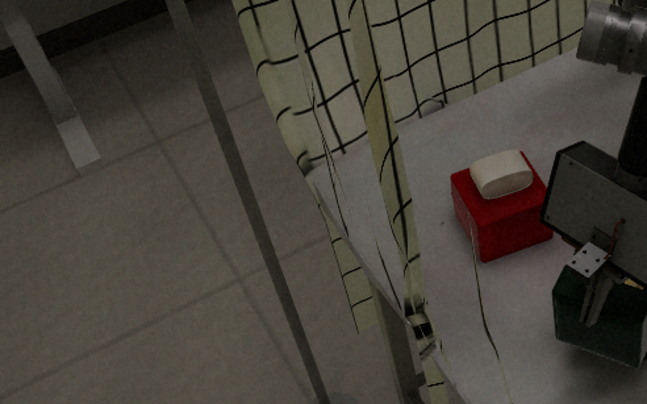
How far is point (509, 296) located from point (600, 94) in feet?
1.334

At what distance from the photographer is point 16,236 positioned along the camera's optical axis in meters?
2.503

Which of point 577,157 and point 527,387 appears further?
point 527,387

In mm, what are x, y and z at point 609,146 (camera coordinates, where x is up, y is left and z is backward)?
(81, -411, -1292)

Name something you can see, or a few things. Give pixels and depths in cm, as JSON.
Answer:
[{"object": "white watch cushion", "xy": [495, 170], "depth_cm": 114.2}]

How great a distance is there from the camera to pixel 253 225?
1.464 metres

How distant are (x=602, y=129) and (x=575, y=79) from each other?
11.7 centimetres

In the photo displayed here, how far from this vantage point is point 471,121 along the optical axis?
1.375 meters

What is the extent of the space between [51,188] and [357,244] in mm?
1561

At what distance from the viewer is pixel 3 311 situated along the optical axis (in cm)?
232.7

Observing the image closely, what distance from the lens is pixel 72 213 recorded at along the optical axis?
252.2cm

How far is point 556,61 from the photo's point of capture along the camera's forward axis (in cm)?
143.4

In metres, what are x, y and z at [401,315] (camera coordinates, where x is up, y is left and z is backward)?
(-0.146, -0.101, -1.175)

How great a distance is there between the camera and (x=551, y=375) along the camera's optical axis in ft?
3.456

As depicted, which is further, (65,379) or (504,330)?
(65,379)

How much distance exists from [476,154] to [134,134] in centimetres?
157.0

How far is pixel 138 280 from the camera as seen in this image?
2310 millimetres
